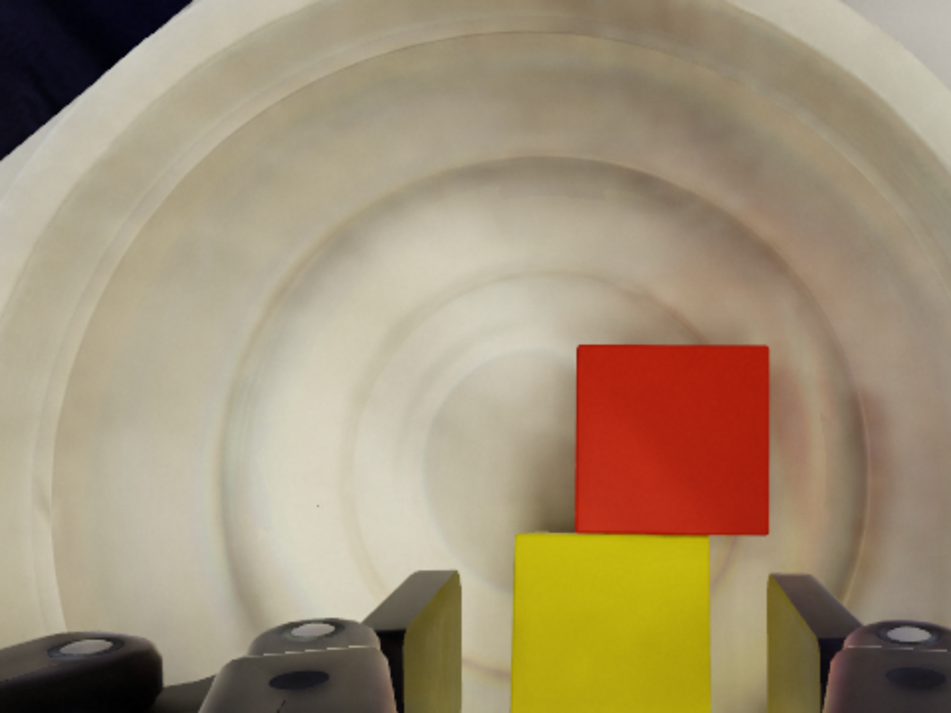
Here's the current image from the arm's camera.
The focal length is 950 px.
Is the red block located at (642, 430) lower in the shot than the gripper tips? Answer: nope
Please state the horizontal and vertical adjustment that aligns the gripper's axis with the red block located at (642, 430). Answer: right 0.005 meters; up 0.030 meters
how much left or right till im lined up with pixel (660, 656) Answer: right 0.007 meters
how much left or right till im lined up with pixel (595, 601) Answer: left 0.002 meters
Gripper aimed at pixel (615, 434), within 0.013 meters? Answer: nope
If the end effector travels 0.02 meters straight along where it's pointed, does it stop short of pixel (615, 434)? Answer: nope
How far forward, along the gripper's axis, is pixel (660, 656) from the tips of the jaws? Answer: 0.006 meters
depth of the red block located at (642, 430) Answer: 0.145 meters
